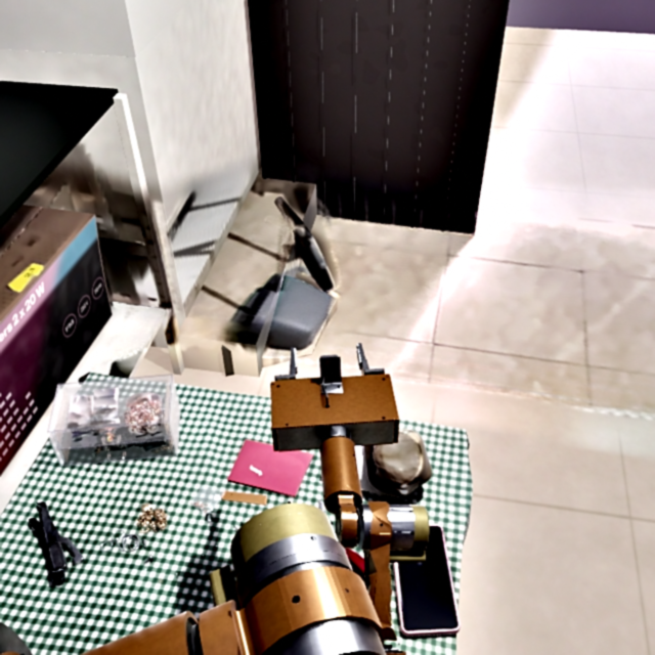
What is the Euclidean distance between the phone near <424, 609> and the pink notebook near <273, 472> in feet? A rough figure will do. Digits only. 1
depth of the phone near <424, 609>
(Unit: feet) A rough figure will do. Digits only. 3
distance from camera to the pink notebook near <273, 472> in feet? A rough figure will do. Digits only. 4
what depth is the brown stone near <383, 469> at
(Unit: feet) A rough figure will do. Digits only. 4
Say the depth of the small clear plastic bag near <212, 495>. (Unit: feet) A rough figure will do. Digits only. 4
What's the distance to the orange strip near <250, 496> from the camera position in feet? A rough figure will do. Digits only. 4
